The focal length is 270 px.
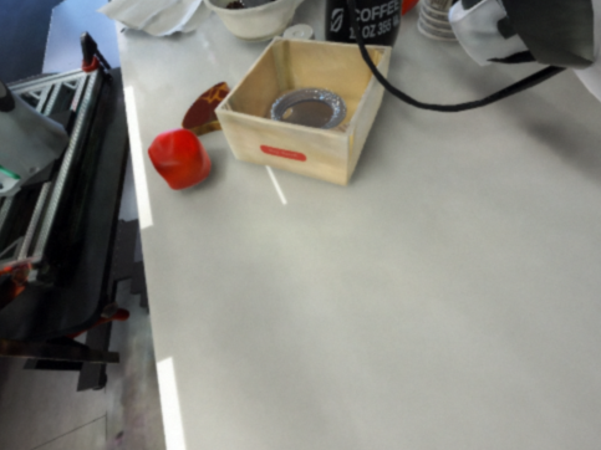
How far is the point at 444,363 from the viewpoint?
0.192m

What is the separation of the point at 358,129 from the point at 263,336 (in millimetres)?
194

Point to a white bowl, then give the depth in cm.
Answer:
(283, 10), 39.3 cm

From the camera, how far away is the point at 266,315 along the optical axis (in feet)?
0.733

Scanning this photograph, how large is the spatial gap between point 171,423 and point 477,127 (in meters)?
0.383

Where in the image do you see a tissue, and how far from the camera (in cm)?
[167,10], 50.3 cm

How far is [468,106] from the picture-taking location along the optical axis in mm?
248

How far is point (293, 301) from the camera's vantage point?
0.226 meters

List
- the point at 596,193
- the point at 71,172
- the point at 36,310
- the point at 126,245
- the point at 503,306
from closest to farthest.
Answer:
the point at 503,306, the point at 596,193, the point at 36,310, the point at 71,172, the point at 126,245

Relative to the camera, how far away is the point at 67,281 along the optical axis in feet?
1.221

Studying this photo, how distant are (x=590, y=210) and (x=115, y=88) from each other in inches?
31.55

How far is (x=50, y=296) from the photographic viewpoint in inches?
14.34

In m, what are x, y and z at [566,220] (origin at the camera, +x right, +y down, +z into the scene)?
(0.222, -0.004, 0.230)

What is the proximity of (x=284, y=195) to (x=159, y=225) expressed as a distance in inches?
5.19

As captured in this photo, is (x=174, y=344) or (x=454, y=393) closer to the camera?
(x=454, y=393)

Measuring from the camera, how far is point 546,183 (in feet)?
0.816

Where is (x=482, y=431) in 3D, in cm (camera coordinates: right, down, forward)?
(11.3, 12.9, 17.2)

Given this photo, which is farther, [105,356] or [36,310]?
[105,356]

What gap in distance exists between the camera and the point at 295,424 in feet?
0.608
